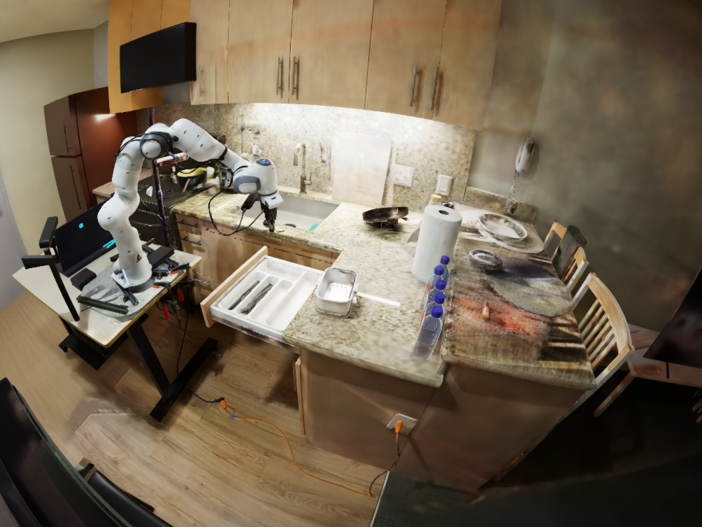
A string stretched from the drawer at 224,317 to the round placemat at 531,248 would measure 1.38 m.
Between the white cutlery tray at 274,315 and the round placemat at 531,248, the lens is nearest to the white cutlery tray.
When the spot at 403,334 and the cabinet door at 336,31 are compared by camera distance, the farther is the cabinet door at 336,31.
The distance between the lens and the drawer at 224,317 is 1.06 m.
